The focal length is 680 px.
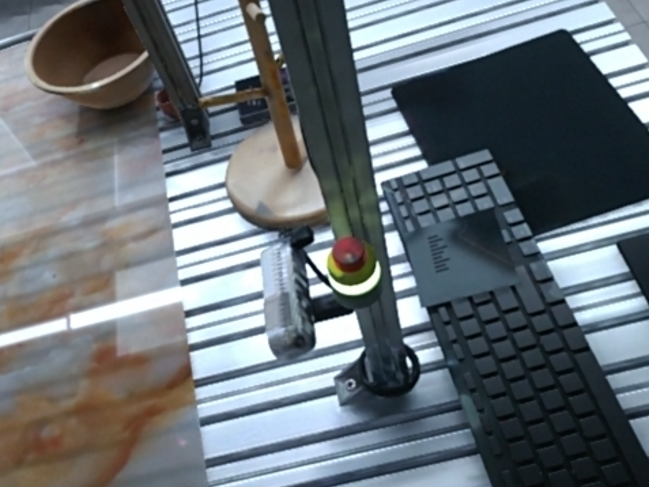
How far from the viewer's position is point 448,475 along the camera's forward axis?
0.546 m

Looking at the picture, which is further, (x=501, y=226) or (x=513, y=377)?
(x=501, y=226)

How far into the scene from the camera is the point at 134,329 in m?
0.681

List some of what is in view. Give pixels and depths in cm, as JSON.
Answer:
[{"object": "keyboard", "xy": [516, 406], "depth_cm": 55.2}]

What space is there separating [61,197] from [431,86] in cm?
45.9

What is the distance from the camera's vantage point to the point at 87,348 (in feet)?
2.222

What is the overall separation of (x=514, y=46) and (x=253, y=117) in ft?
1.021

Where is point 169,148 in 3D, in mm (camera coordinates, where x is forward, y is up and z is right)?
(831, 116, -191)

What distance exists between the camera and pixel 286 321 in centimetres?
43.9

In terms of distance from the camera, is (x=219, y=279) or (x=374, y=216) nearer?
(x=374, y=216)

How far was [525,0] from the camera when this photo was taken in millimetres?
875

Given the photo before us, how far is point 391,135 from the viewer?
2.543 ft

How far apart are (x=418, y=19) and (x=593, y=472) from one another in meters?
0.586

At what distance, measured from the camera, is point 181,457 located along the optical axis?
592 mm

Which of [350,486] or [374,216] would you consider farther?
[350,486]

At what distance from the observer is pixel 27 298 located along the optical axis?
73.0 centimetres

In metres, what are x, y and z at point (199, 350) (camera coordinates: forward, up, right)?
(0.655, -0.105, -0.123)

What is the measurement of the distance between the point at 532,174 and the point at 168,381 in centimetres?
41.4
